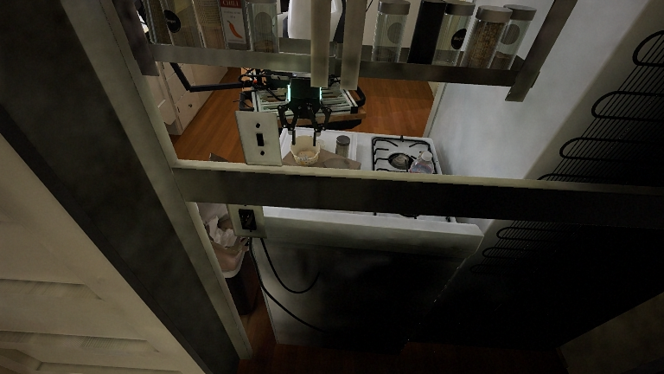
(1) Depth to the spice jar near (x=489, y=31), please. [centimetres] A rough figure will do.
Solution: 40 centimetres
(2) What is the distance between the camera and point (x=517, y=320) (centimetres)? A rough figure will do.
Solution: 121 centimetres
(3) The spice jar near (x=489, y=31) to point (x=517, y=320), how far (centimetres)? A rough figure will do.
Solution: 125 centimetres
